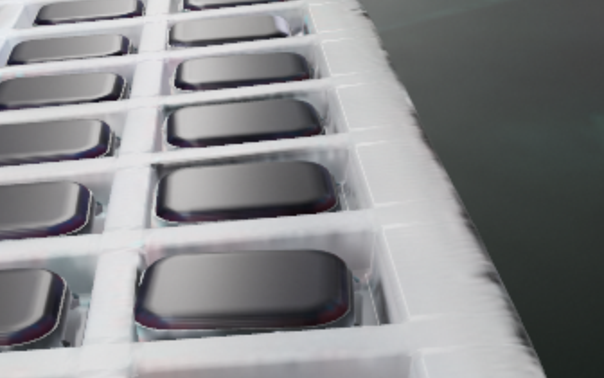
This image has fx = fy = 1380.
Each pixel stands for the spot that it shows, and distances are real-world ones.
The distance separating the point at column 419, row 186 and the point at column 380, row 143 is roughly 1.4 in.
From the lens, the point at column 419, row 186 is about 12.7 in away.
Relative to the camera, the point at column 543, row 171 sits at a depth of 19.9 in.
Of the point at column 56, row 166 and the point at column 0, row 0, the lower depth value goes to the point at column 56, row 166.
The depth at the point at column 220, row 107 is 15.6 in.
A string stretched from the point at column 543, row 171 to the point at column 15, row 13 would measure 8.5 in.
